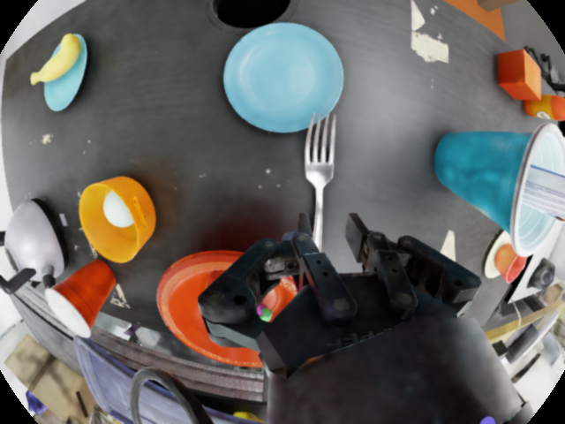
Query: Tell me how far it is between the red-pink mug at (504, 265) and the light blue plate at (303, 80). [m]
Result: 0.364 m
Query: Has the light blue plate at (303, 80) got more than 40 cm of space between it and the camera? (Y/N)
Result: N
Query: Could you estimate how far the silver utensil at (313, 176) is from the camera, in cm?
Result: 19.6 cm
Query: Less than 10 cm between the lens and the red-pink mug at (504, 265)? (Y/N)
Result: N
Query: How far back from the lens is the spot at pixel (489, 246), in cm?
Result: 23.1 cm
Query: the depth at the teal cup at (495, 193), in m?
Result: 0.104 m
